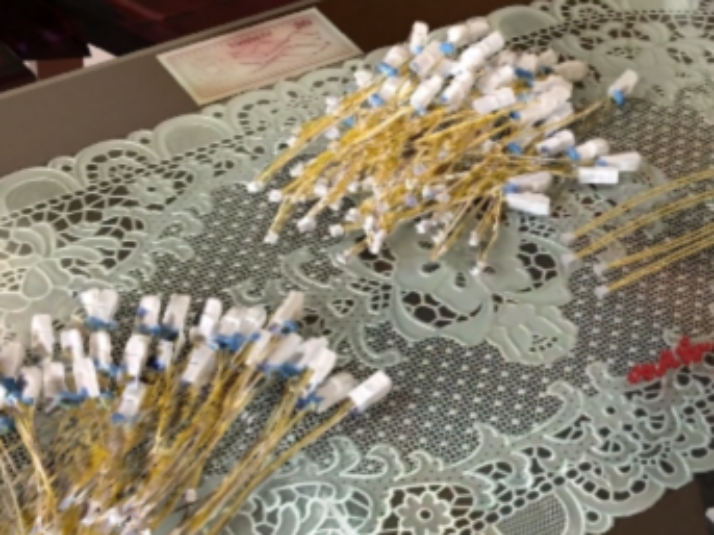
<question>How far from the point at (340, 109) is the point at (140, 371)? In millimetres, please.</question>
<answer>262</answer>
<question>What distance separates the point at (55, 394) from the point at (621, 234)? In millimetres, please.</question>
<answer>360</answer>
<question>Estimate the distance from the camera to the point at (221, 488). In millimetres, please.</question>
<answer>708</answer>
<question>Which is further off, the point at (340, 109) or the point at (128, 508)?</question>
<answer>point at (340, 109)</answer>
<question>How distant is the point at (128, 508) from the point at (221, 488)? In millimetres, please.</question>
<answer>48</answer>
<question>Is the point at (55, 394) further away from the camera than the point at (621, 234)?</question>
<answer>No</answer>
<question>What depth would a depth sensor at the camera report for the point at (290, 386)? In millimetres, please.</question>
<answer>744</answer>
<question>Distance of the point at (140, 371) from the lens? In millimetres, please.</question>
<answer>752</answer>
